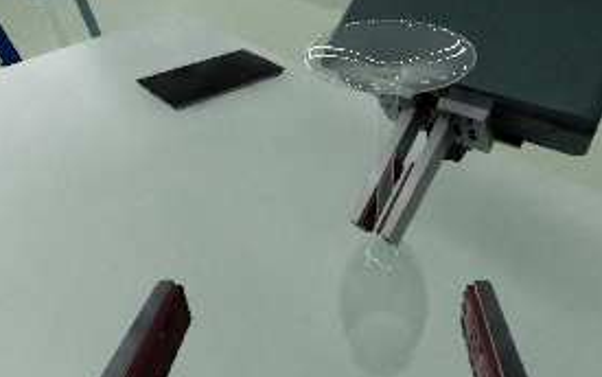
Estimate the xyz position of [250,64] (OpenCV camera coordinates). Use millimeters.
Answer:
(-87, -219, 722)

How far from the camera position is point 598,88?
156 mm

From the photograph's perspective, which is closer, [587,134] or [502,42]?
[587,134]

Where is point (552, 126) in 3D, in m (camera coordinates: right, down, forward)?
(0.113, -0.028, 0.167)

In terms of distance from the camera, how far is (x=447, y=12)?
7.92 inches

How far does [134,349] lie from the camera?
0.385 ft

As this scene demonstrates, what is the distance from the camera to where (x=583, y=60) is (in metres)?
0.161

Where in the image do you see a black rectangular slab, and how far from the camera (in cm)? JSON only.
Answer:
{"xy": [169, 84], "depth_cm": 69.4}

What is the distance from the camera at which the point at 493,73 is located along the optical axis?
0.179m

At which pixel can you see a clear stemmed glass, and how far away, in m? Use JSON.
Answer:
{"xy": [381, 270], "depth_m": 0.217}

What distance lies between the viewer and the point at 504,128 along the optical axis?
202 mm

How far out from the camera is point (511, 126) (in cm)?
19.6

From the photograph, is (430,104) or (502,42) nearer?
(502,42)

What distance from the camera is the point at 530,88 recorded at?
169mm

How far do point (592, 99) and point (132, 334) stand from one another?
7.39 inches

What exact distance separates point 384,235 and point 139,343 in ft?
0.365

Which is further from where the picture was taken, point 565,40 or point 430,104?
point 430,104

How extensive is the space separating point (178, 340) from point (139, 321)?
15mm
